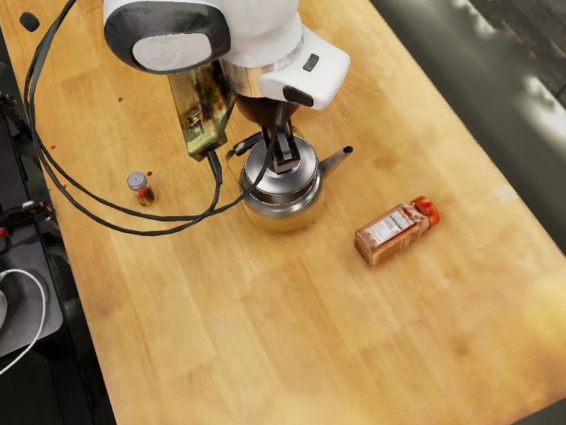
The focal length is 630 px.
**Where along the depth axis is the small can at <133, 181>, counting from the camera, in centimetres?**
~85.9 cm.

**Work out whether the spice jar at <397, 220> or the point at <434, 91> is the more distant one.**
The point at <434, 91>.

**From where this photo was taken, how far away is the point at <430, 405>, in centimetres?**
~73.8 cm.

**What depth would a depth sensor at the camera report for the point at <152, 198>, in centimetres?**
~89.6 cm.

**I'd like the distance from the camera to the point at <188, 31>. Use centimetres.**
~52.4 cm.

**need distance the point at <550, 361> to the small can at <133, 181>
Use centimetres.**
~57.4 cm.

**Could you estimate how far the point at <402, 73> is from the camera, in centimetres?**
~97.4 cm.

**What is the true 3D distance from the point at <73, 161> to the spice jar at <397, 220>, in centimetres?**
~50.0 cm.

